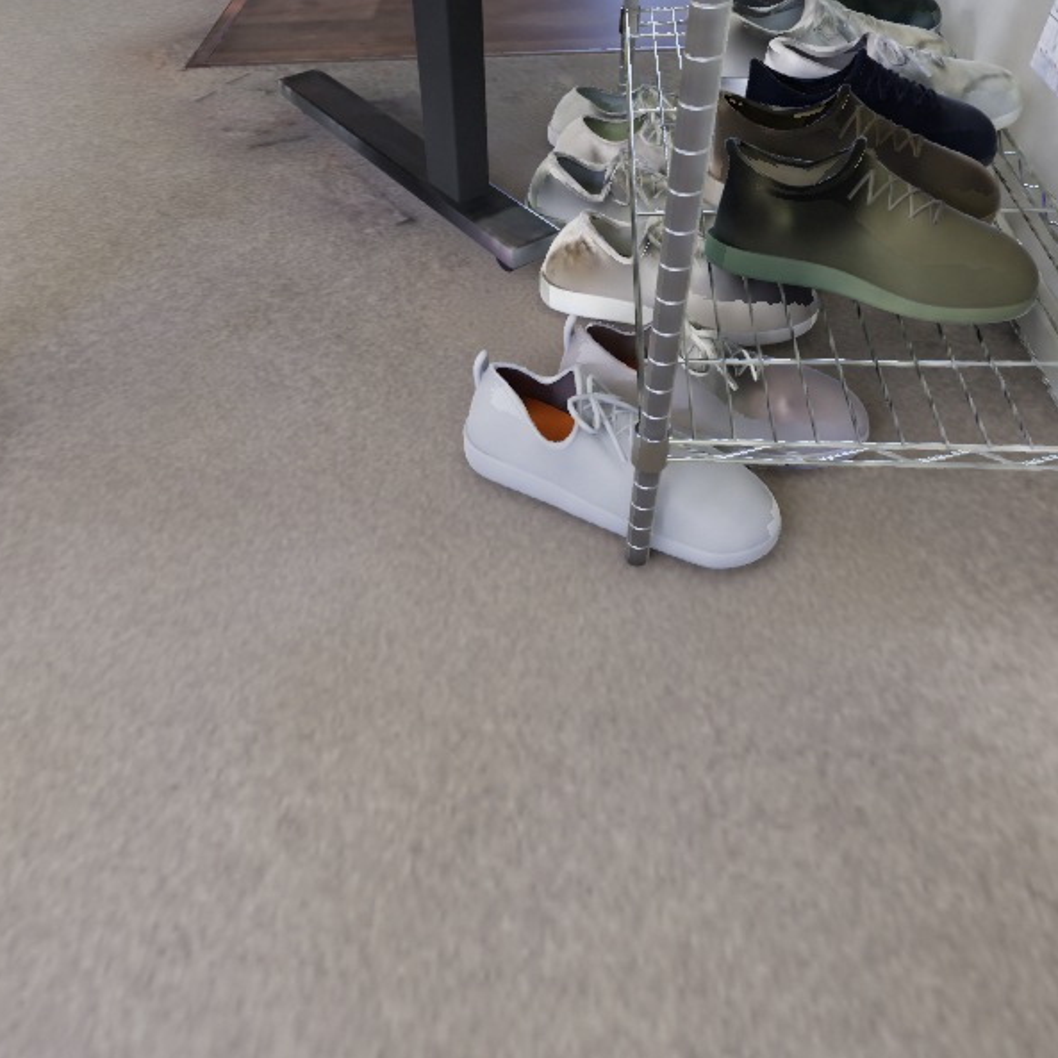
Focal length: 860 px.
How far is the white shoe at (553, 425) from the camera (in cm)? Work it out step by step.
Actual span ≈ 12.5 cm
Edge pixels: (541, 500), (563, 371)
Span in pixels = sqrt((563 - 541)^2 + (500 - 371)^2) = 131 px
Depth = focal length * actual span / span in pixels = 860 * 12.5 / 131 = 82.1 cm
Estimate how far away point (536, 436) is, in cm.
77.3
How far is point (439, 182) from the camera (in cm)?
112.5
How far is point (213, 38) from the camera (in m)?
1.721
